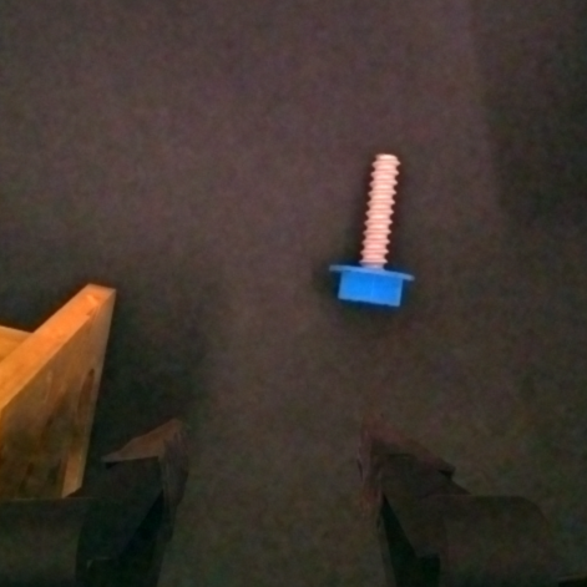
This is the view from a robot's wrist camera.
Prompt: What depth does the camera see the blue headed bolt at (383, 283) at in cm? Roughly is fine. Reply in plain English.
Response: The depth of the blue headed bolt at (383, 283) is 28 cm.

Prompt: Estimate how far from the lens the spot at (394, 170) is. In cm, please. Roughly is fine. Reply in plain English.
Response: In camera coordinates, the spot at (394, 170) has a depth of 29 cm.

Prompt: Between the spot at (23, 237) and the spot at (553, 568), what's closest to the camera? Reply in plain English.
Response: Of the spot at (553, 568) and the spot at (23, 237), the one nearer the lens is the spot at (553, 568).

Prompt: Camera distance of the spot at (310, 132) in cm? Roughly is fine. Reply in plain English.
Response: The estimated depth of the spot at (310, 132) from the camera is 30 cm.

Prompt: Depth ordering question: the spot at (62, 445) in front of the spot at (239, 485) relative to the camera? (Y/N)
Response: Y.

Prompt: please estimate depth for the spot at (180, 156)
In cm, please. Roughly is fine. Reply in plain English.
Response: Seen from the camera, the spot at (180, 156) lies at a depth of 30 cm.

